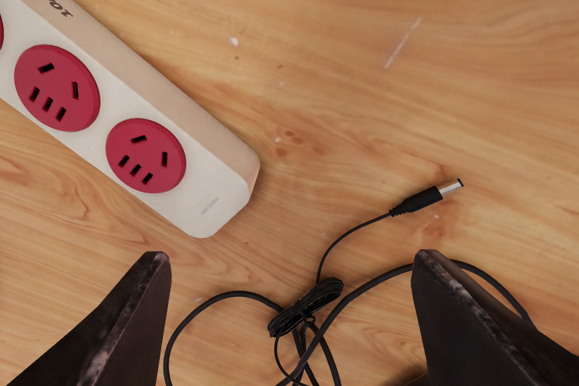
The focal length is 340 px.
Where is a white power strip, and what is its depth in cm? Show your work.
Location: (152, 123)
Edge pixels: (36, 124), (112, 33)
Size in pixels = sqrt((112 - 36)^2 + (124 - 33)^2) = 119 px
Real size: about 5.3 cm
Depth = focal length * real size / size in pixels = 340 * 5.3 / 119 = 15.1 cm
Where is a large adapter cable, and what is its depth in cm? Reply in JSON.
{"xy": [296, 375], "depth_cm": 22.3}
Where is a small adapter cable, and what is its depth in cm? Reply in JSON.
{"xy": [303, 308], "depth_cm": 20.9}
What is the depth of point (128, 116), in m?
0.14
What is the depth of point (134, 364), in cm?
7.5
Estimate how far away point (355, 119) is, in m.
0.16
